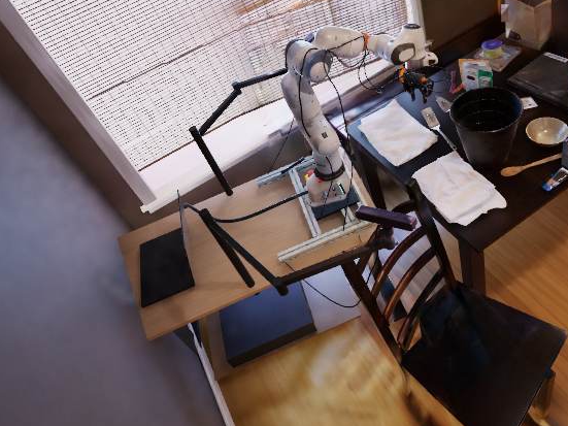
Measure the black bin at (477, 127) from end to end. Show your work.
Physical span ≈ 32.9 cm
Edge pixels: (469, 161), (494, 86)
Span in the image = √((494 - 469)² + (161 - 86)²) = 79 px
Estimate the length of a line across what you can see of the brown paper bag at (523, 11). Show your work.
Physical span ≈ 23.9 cm
Edge pixels: (501, 13), (551, 9)
Span in the image = √((551 - 501)² + (13 - 9)²) = 50 px
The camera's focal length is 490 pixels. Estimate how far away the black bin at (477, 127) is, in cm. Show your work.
Distance = focal length × physical span / span in the image = 490 × 32.9 / 79 = 204.1 cm
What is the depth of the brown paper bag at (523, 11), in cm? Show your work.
Distance = focal length × physical span / span in the image = 490 × 23.9 / 50 = 234.2 cm
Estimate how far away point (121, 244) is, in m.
2.28
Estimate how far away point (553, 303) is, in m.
2.34
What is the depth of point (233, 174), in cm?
298.4
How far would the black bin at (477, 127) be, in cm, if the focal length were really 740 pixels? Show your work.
Distance = focal length × physical span / span in the image = 740 × 32.9 / 79 = 308.2 cm
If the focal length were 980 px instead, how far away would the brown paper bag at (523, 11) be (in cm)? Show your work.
Distance = focal length × physical span / span in the image = 980 × 23.9 / 50 = 468.4 cm
